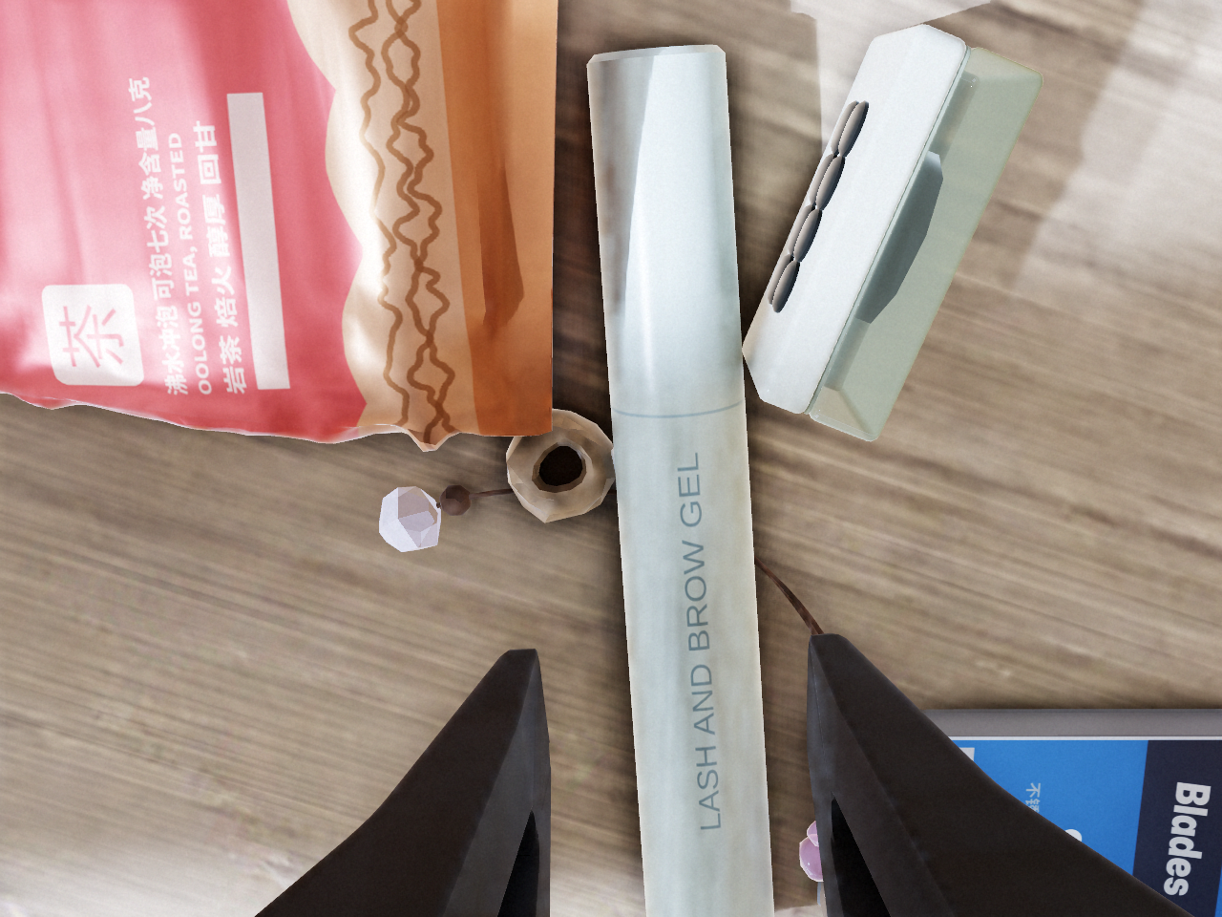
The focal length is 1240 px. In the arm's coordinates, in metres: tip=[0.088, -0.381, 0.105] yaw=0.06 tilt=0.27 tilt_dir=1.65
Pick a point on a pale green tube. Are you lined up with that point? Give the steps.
Pale green tube: pixel (639, 195)
Going straight down, the gripper lands at: (670, 601)
Error right in the image ≈ 0.000 m
Error up in the image ≈ 0.044 m
Image right, in the arm's axes = (cos(yaw), sin(yaw)) = (cos(0.06), sin(0.06)) = (0.998, 0.060)
Image up, in the arm's axes = (-sin(yaw), cos(yaw)) = (-0.060, 0.998)
Move = error right × image right + error up × image up = 0.000 × (0.998, 0.060) + 0.044 × (-0.060, 0.998) = (-0.003, 0.044) m
Goal = tip + move = (0.088, -0.381) + (-0.003, 0.044) = (0.085, -0.337) m
Distance to move = √((-0.003)² + 0.044²) = 0.044 m
Lined up (within 0.02 m)? 0.044 ≥ 0.02, so no
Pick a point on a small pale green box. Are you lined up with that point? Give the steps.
Small pale green box: pixel (873, 303)
Going straight down, the gripper lands at: (670, 601)
Error right in the image ≈ 0.021 m
Error up in the image ≈ 0.034 m
Image right, in the arm's axes = (cos(yaw), sin(yaw)) = (cos(0.06), sin(0.06)) = (0.998, 0.060)
Image up, in the arm's axes = (-sin(yaw), cos(yaw)) = (-0.060, 0.998)
Move = error right × image right + error up × image up = 0.021 × (0.998, 0.060) + 0.034 × (-0.060, 0.998) = (0.019, 0.035) m
Goal = tip + move = (0.088, -0.381) + (0.019, 0.035) = (0.107, -0.346) m
Distance to move = √(0.019² + 0.035²) = 0.040 m
Lined up (within 0.02 m)? 0.040 ≥ 0.02, so no
